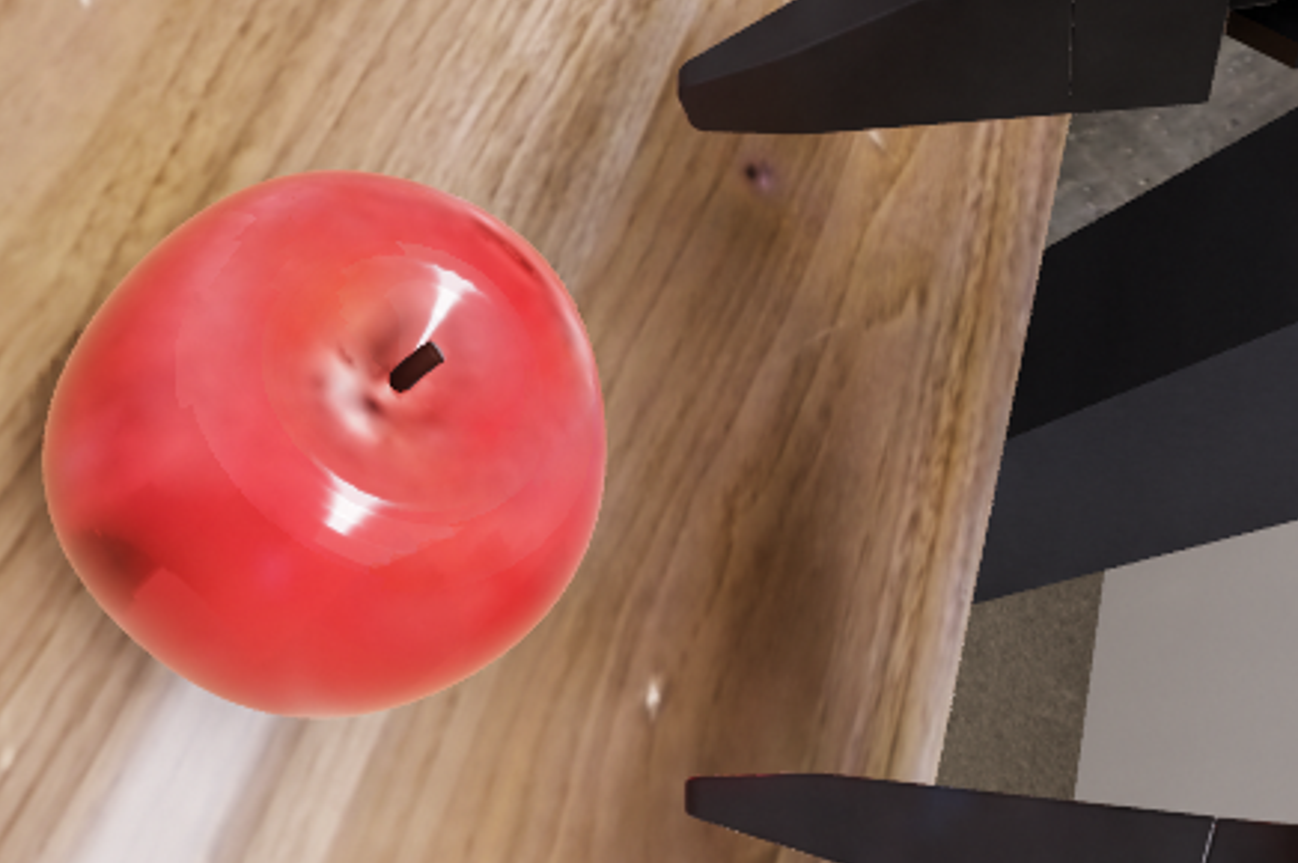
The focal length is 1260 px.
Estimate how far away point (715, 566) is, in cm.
24.4
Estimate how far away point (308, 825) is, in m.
0.194
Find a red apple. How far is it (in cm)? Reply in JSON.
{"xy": [212, 456], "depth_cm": 13.7}
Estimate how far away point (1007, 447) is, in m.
0.717
